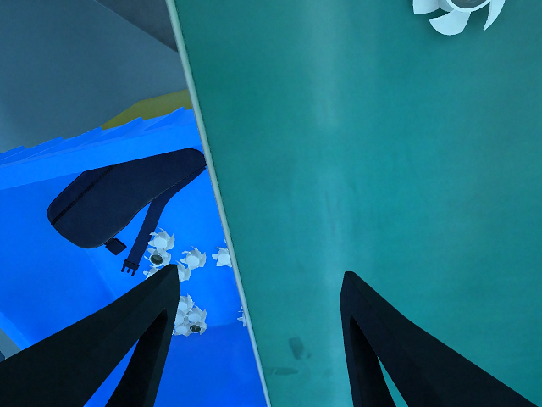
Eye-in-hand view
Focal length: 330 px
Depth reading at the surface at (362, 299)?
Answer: The distance from the camera to the surface at (362, 299) is 9 centimetres.
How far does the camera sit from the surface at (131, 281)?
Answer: As far as I can tell, the surface at (131, 281) is 62 centimetres from the camera.
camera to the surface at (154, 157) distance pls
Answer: In camera coordinates, the surface at (154, 157) has a depth of 46 centimetres.
